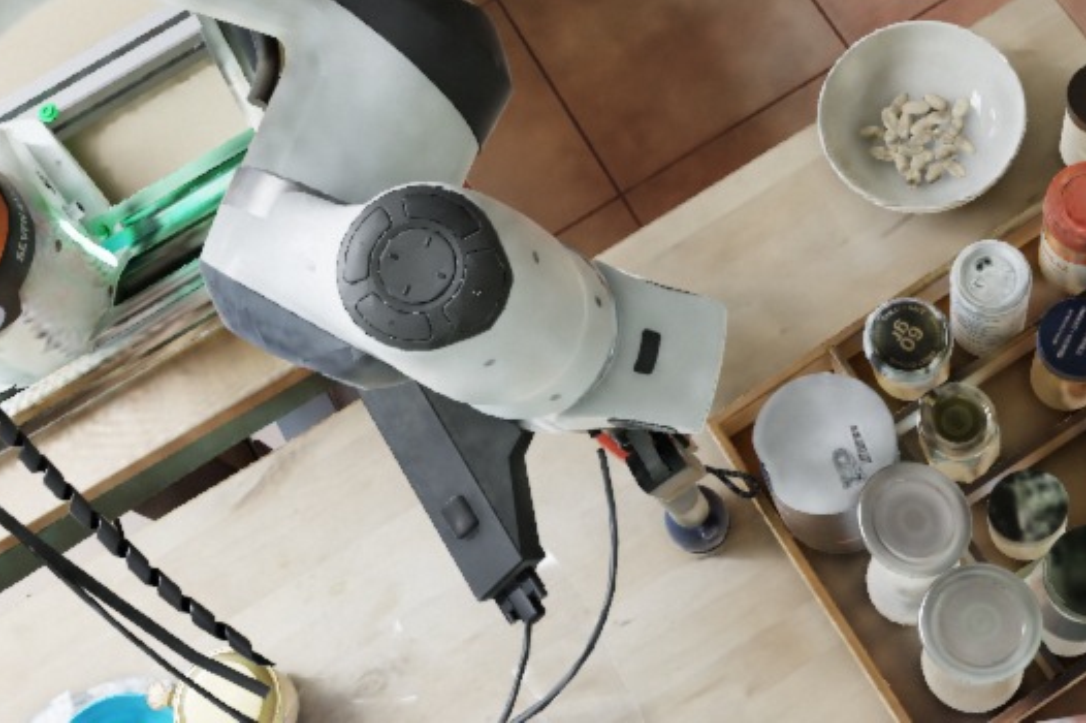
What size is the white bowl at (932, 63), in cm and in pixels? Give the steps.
Actual span ≈ 14.4 cm
Edges: (817, 116), (1026, 116)
Apparent span = 1026 - 817 = 209 px
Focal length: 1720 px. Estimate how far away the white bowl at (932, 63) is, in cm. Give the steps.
Distance = focal length × actual span / apparent span = 1720 × 14.4 / 209 = 118.5 cm
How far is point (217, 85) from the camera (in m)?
1.417
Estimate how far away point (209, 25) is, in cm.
139.2
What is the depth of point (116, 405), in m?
1.336
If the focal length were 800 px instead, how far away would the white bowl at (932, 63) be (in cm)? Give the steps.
Distance = focal length × actual span / apparent span = 800 × 14.4 / 209 = 55.1 cm
